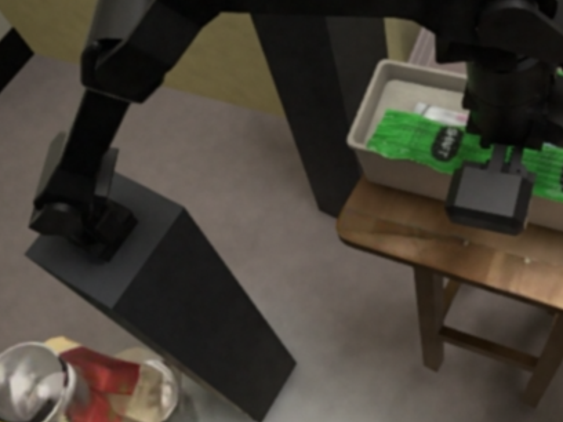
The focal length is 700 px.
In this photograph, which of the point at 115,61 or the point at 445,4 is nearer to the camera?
the point at 445,4

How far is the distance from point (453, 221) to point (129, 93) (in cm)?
26.5

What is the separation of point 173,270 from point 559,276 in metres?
0.442

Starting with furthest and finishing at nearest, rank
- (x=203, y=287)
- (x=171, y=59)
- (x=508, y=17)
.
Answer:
1. (x=203, y=287)
2. (x=171, y=59)
3. (x=508, y=17)

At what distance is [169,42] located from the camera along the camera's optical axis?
1.462ft

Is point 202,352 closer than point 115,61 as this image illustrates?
No

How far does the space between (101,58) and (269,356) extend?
90.1cm

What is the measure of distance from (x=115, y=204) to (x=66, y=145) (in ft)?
0.668

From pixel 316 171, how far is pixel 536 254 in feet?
2.392

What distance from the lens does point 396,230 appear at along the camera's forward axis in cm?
74.9

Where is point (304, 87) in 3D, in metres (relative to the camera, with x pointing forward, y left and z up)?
(1.123, -0.037, 0.199)

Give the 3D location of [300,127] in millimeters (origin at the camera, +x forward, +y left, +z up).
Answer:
(1264, -34, 151)

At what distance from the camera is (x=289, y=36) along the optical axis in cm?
101.4

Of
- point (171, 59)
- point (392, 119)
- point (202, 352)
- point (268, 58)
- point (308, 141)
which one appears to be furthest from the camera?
point (308, 141)

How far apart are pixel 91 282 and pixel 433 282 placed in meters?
0.442

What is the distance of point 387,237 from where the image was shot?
74.8cm

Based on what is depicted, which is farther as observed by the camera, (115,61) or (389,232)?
(389,232)

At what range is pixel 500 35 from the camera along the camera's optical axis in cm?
40.3

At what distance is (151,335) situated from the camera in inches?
34.64

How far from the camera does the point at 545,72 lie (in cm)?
46.7

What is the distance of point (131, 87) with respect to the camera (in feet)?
1.584

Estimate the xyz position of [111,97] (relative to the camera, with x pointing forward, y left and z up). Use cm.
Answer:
(53.6, 12.9, 8.7)

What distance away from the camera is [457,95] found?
2.382 feet
